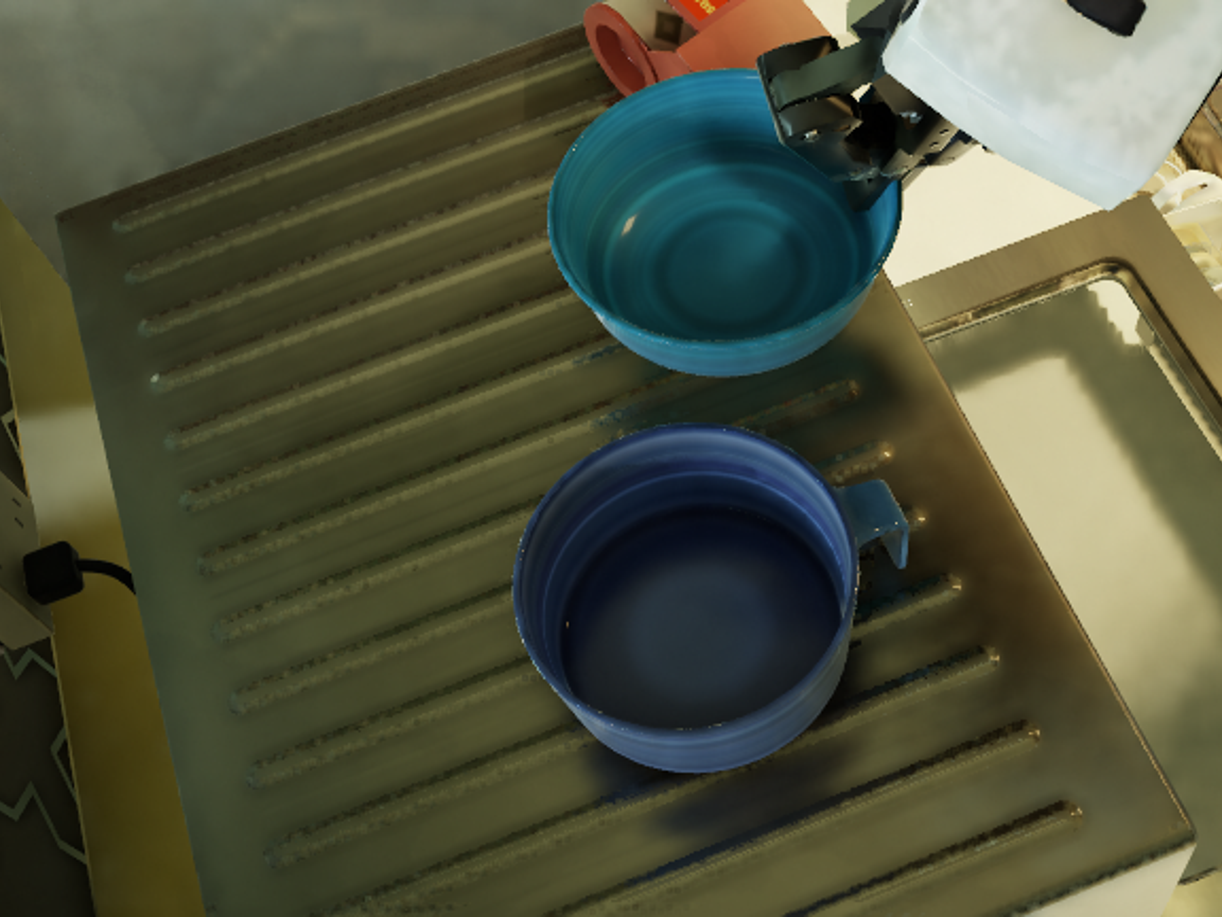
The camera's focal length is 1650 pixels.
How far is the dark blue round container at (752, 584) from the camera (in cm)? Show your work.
Real size ≈ 11.1 cm
Edge pixels: (604, 742), (775, 439)
Size in the image = √((775 − 604)² + (742 − 439)²) = 348 px
Depth = focal length × real size / size in the image = 1650 × 11.1 / 348 = 52.6 cm
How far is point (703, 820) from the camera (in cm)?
52.1
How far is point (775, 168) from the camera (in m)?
0.592
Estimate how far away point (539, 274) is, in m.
0.638
